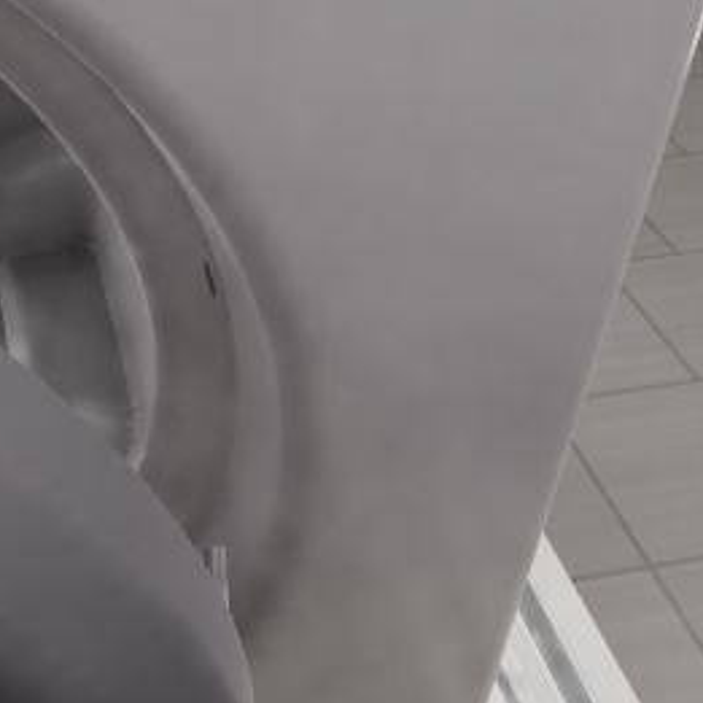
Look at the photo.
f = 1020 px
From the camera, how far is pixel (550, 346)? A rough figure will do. 17 cm.
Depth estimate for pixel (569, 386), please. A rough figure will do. 18 cm.
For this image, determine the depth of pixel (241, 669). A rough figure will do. 13 cm.
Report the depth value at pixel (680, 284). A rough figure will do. 196 cm.
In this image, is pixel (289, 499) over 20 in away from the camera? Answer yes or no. No.
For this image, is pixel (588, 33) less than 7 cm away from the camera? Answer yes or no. No.
